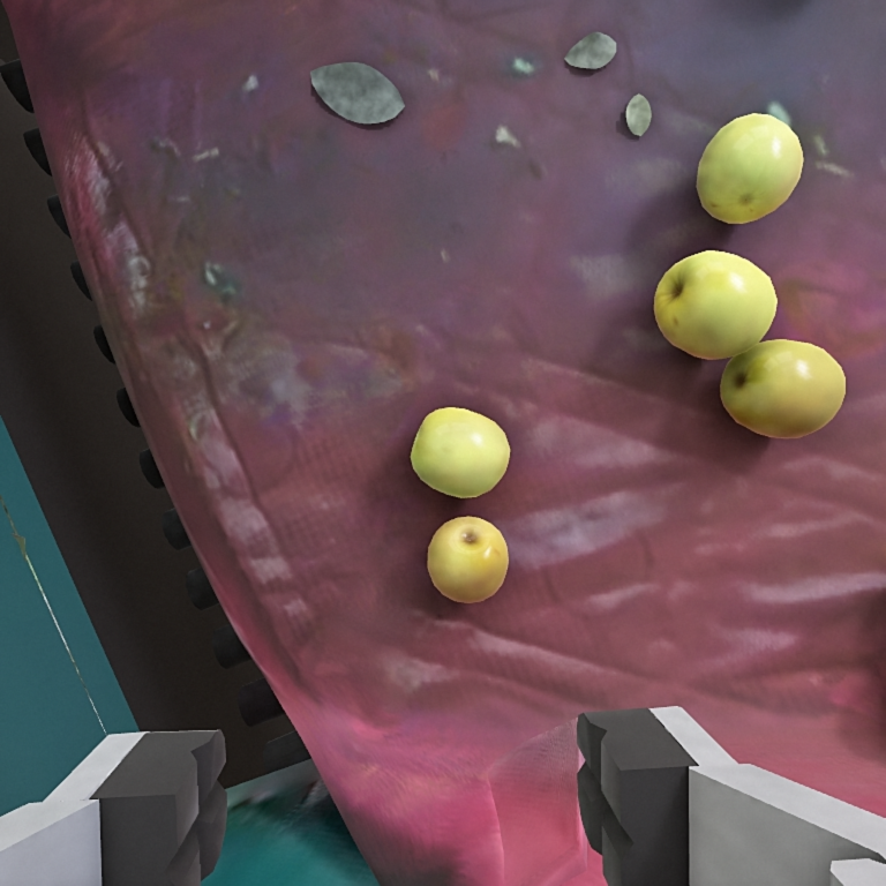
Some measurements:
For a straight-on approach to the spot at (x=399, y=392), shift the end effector 0.2 cm to the left and 6.3 cm up.
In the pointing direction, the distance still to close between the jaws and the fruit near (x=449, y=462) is 10.1 cm.
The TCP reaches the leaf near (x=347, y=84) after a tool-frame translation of 2.1 cm to the left, 17.6 cm up and 13.2 cm forward.
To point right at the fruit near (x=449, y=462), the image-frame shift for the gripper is up.
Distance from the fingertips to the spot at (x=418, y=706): 13.8 cm.
